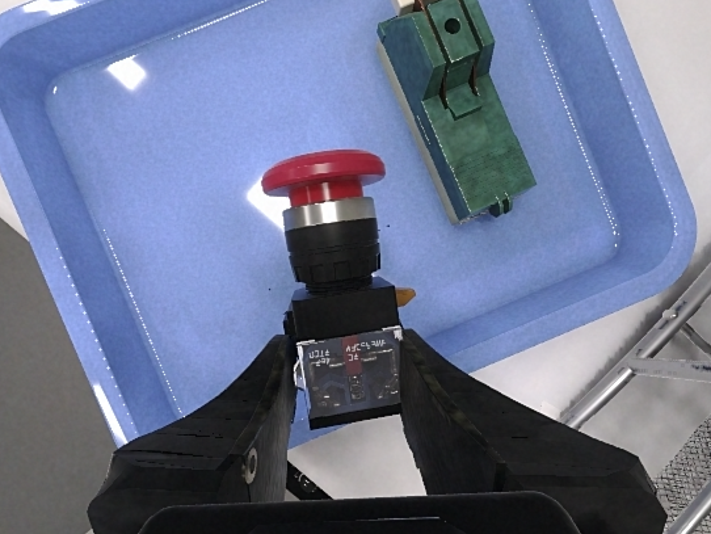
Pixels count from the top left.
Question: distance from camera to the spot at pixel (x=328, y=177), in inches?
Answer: Roughly 3.6 inches from the viewpoint.

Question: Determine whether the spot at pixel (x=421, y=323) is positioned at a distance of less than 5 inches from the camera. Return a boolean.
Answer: False

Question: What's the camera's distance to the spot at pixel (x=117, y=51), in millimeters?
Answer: Around 194 millimeters.

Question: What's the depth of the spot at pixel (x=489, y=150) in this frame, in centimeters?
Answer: Somewhere near 18.2 centimeters.

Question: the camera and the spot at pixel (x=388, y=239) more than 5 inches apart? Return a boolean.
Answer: True

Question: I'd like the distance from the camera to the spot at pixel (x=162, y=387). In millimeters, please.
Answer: It's roughly 195 millimeters from the lens.

